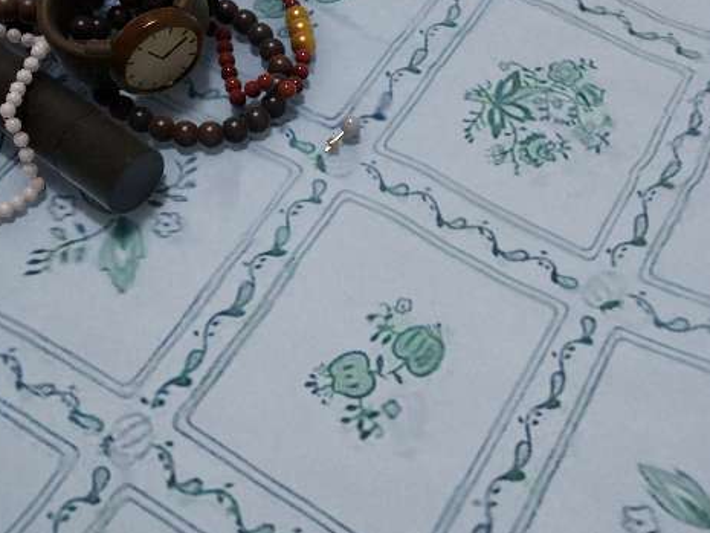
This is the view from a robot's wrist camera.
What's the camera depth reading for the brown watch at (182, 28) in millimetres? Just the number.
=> 252
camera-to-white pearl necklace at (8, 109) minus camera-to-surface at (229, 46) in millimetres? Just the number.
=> -39
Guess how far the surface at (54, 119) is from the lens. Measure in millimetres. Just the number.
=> 240
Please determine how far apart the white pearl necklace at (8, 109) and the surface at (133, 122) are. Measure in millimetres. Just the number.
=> 36
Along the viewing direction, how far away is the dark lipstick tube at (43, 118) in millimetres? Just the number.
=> 241
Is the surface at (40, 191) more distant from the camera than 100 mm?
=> yes
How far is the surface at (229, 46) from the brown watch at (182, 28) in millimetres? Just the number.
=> 24
